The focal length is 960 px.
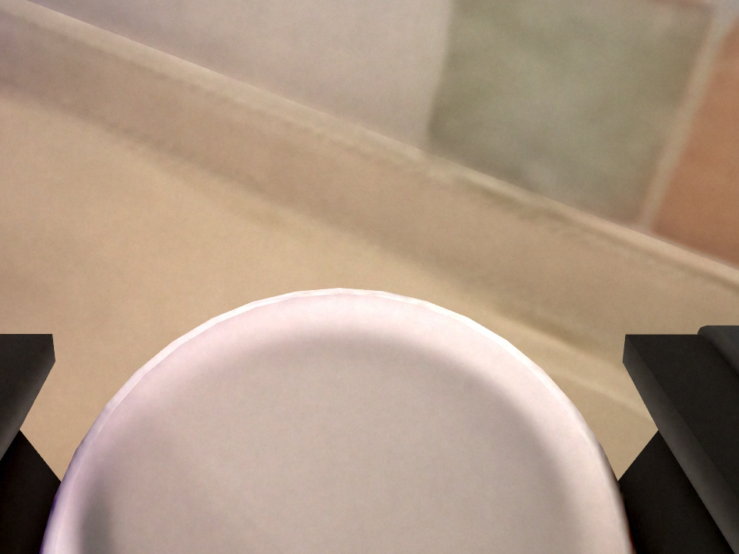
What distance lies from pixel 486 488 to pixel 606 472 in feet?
0.04

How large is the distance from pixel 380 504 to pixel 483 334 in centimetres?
2.2

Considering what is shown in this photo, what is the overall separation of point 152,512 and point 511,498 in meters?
0.03

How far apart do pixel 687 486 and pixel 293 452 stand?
0.04 meters

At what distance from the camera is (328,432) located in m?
0.09

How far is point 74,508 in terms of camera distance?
88 millimetres

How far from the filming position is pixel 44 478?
0.10m

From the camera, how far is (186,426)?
9.3 cm

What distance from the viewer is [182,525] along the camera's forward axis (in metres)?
0.09

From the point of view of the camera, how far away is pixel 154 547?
0.282 ft

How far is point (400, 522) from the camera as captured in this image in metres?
0.09

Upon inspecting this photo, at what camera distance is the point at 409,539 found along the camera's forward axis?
0.09 m

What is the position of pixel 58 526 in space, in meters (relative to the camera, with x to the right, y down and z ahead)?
(-0.028, 0.023, 0.087)

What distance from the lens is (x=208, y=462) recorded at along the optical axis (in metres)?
0.09

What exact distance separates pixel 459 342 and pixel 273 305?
0.02m

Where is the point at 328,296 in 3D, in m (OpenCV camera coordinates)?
(-0.004, 0.002, 0.102)

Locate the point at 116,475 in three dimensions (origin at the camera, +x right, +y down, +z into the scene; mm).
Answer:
(-24, 19, 90)
